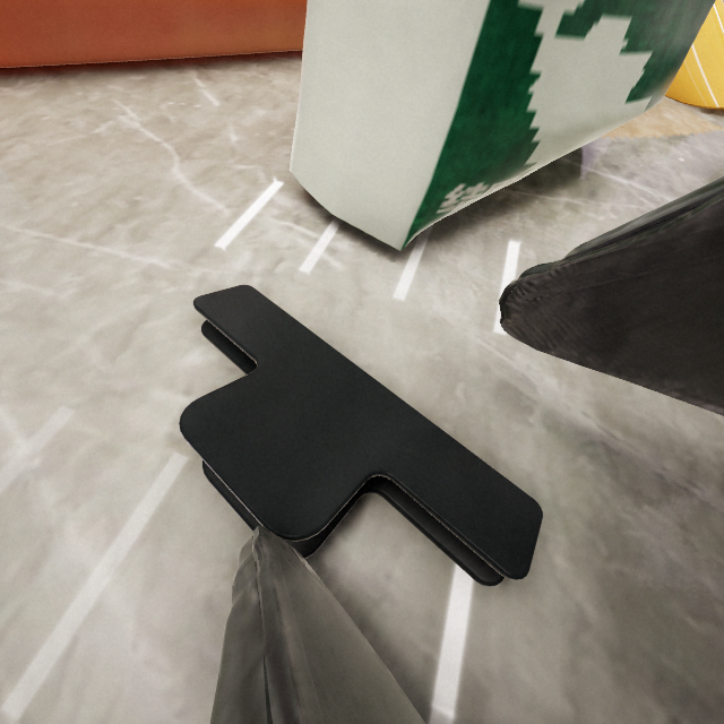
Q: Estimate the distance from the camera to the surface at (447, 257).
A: 11.9 cm
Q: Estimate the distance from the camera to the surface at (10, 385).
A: 8.6 cm
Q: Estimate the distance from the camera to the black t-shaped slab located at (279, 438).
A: 6.3 cm
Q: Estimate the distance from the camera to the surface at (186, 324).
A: 9.9 cm
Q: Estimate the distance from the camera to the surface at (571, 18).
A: 7.3 cm
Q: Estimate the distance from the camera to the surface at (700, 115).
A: 19.6 cm
